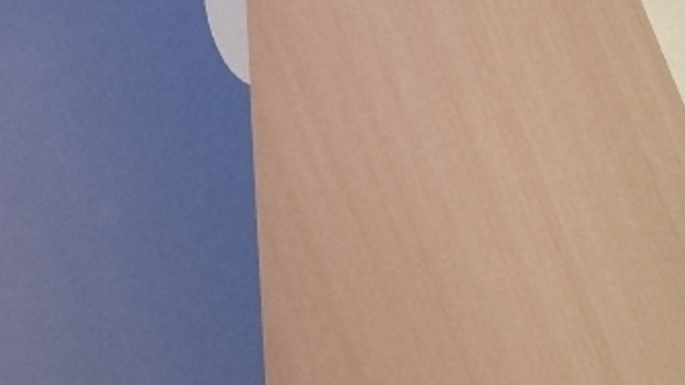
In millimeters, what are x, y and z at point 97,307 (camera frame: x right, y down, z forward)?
(-41, 19, 233)

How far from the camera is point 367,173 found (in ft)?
1.126

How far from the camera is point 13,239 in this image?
22.8cm

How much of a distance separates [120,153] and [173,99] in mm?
18

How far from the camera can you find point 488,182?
371mm

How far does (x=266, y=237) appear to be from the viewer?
316mm

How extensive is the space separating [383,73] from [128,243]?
134mm

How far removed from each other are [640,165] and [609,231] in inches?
1.22

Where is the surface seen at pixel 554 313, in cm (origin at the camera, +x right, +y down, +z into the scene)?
(5.5, 3.2, 36.8)

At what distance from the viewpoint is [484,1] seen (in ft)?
1.306

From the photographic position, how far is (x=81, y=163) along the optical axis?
24.2 centimetres

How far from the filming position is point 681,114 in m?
0.440

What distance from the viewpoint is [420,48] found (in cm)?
37.3

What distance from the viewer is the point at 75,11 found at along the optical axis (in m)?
0.253

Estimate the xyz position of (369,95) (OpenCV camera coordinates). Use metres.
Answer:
(0.007, -0.024, 0.354)
